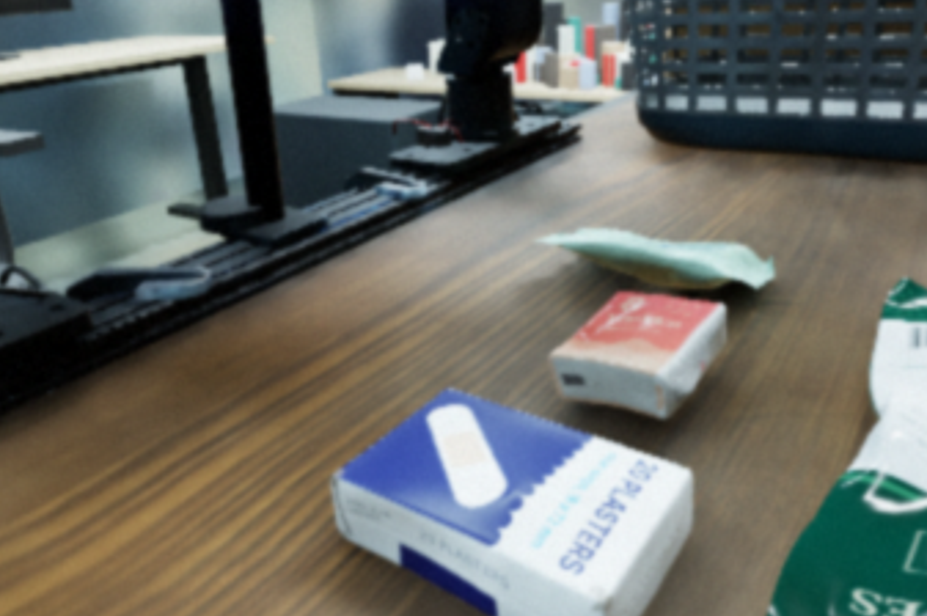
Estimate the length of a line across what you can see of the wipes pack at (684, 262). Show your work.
Real size ~ 12.1 cm
Endpoints: (567, 249), (772, 273)
Size in the image = sqrt((772 - 567)**2 + (273 - 249)**2) = 206 px
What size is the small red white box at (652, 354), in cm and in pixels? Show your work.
Real size ~ 6.2 cm
Endpoints: (566, 342), (709, 363)
Size in the image = sqrt((709 - 566)**2 + (363 - 342)**2) = 145 px
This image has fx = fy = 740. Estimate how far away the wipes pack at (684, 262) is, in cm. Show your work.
Depth = focal length * real size / size in the image = 740 * 12.1 / 206 = 43.5 cm
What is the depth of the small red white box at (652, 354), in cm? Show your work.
Depth = focal length * real size / size in the image = 740 * 6.2 / 145 = 31.6 cm
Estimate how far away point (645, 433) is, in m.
0.31
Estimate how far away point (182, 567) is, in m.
0.25
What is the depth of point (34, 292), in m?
0.36
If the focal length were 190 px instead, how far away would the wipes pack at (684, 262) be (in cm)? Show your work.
Depth = focal length * real size / size in the image = 190 * 12.1 / 206 = 11.2 cm
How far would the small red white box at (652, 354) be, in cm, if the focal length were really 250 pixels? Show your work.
Depth = focal length * real size / size in the image = 250 * 6.2 / 145 = 10.7 cm
